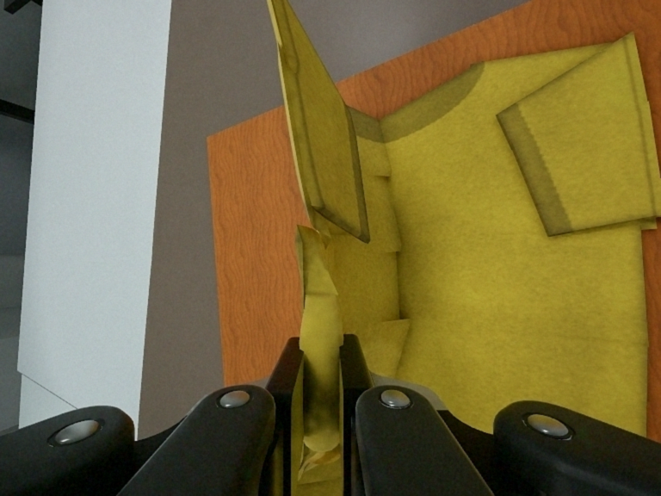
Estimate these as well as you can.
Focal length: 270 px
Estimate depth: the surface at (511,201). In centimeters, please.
20.0 cm from the camera.
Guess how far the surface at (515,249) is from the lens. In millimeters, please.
It's roughly 198 mm from the lens.
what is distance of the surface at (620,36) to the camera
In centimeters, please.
About 18.0 cm.
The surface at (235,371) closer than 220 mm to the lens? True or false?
false
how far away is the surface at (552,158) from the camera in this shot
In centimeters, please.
Estimated at 18.6 cm.
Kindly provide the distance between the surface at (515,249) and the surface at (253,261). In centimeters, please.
My estimate is 25.0 cm.
